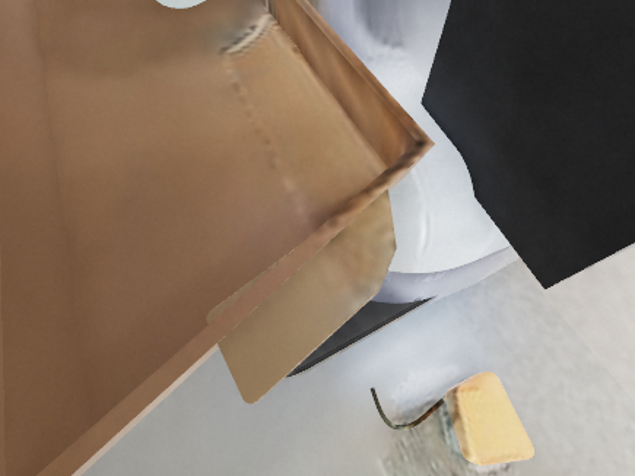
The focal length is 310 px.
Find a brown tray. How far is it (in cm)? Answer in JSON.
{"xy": [272, 231], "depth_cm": 15.8}
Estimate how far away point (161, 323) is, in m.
0.135
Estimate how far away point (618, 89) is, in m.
0.107
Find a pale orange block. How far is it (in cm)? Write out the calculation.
Pixel: (499, 427)
Opposite edges: (456, 439), (514, 410)
Apparent size = sqrt((514 - 456)**2 + (439 - 410)**2) = 65 px
Real size ~ 8.8 cm
Depth = focal length * real size / apparent size = 310 * 8.8 / 65 = 42.0 cm
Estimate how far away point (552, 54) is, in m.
0.123
